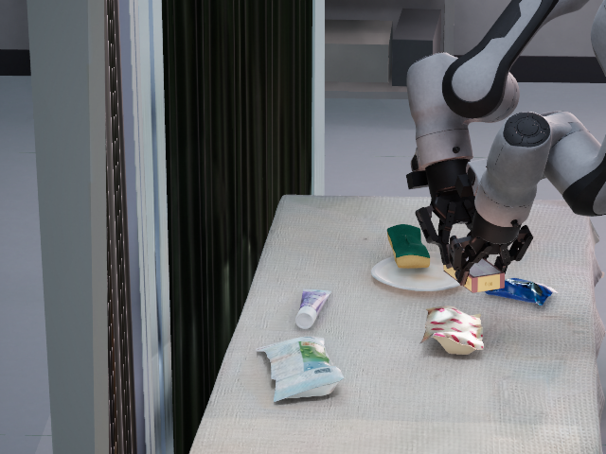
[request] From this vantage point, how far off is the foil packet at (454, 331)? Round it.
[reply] 3.6 m.
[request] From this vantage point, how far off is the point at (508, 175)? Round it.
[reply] 3.4 m.
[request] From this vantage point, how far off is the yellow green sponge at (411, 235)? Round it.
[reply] 4.0 m.
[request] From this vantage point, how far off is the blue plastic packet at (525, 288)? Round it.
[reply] 3.8 m.
